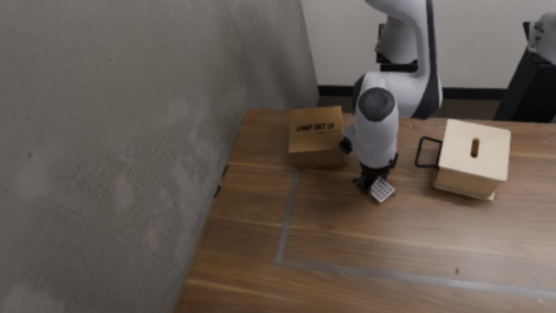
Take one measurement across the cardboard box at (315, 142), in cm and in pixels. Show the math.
Actual size ≈ 17.0 cm
Edges: (313, 108), (317, 166)
Size in pixels = √((317 − 313)² + (166 − 108)²) = 58 px
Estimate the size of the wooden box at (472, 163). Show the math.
Actual size ≈ 18.2 cm
Edges: (465, 194), (482, 125)
Size in pixels = √((482 − 465)² + (194 − 125)²) = 71 px
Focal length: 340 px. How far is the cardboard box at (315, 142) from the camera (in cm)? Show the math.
Distance = focal length × actual size / size in pixels = 340 × 17.0 / 58 = 99.7 cm
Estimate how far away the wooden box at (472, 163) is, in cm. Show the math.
Distance = focal length × actual size / size in pixels = 340 × 18.2 / 71 = 87.2 cm
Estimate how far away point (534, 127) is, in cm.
97.3
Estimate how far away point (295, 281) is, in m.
0.826
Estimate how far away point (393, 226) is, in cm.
86.9
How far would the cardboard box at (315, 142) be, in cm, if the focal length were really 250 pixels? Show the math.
Distance = focal length × actual size / size in pixels = 250 × 17.0 / 58 = 73.3 cm
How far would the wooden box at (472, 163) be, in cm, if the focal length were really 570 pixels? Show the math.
Distance = focal length × actual size / size in pixels = 570 × 18.2 / 71 = 146.1 cm
